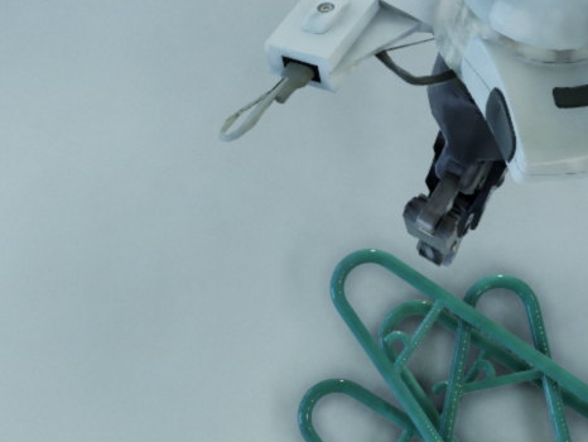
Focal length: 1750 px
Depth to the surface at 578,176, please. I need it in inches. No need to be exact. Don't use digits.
Thirty-one inches.
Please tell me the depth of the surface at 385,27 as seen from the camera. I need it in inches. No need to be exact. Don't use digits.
Thirty-three inches.
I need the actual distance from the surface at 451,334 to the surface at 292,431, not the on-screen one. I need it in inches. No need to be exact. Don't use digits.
Four inches.
